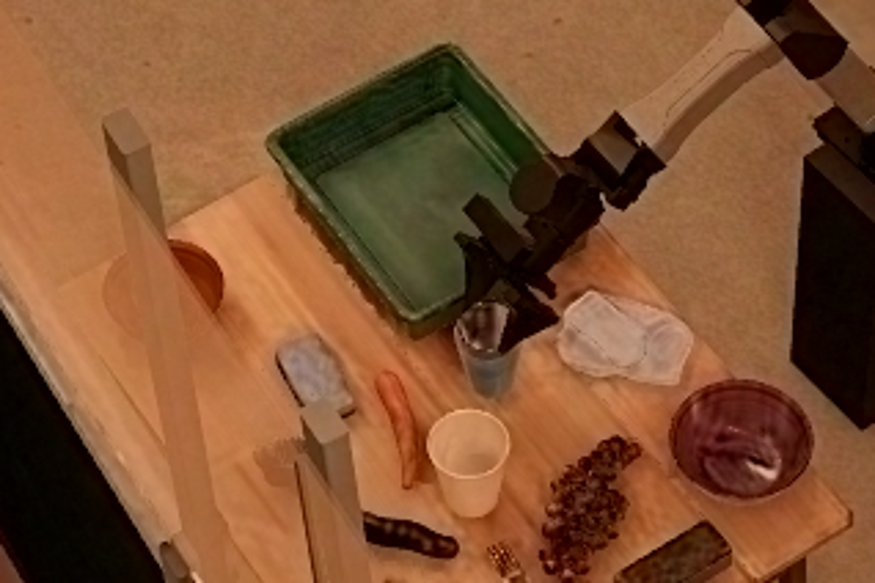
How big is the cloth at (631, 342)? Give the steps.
True size: about 14.8 cm
Edges: (564, 326), (687, 357)
Apparent size = sqrt((687 - 564)^2 + (357 - 326)^2) = 127 px
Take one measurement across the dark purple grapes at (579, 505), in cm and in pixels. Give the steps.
True size: about 8.3 cm
Edges: (553, 499), (624, 517)
Apparent size = sqrt((624 - 553)^2 + (517 - 499)^2) = 73 px
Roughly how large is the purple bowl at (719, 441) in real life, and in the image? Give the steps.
True size: about 14.7 cm
Edges: (696, 393), (789, 486)
Apparent size = sqrt((789 - 696)^2 + (486 - 393)^2) = 132 px
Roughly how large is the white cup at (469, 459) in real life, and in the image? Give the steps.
True size: about 12.1 cm
Edges: (469, 410), (469, 516)
Apparent size = 516 - 410 = 106 px
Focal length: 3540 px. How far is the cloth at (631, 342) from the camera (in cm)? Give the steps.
Distance from the camera = focal length * true size / apparent size = 3540 * 14.8 / 127 = 412.5 cm
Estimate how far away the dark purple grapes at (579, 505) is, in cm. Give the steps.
Distance from the camera = focal length * true size / apparent size = 3540 * 8.3 / 73 = 402.5 cm
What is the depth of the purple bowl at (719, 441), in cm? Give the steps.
Distance from the camera = focal length * true size / apparent size = 3540 * 14.7 / 132 = 394.2 cm
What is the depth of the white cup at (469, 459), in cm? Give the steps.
Distance from the camera = focal length * true size / apparent size = 3540 * 12.1 / 106 = 404.1 cm
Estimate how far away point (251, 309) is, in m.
4.17
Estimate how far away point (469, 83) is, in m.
4.30
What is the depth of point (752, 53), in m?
3.86
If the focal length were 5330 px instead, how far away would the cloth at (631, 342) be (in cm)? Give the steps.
Distance from the camera = focal length * true size / apparent size = 5330 * 14.8 / 127 = 621.1 cm
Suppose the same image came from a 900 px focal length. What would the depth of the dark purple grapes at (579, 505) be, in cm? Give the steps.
Distance from the camera = focal length * true size / apparent size = 900 * 8.3 / 73 = 102.3 cm
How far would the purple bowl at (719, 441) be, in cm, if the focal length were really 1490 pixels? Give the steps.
Distance from the camera = focal length * true size / apparent size = 1490 * 14.7 / 132 = 165.9 cm
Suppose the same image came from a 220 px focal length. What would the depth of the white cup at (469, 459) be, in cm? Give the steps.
Distance from the camera = focal length * true size / apparent size = 220 * 12.1 / 106 = 25.1 cm
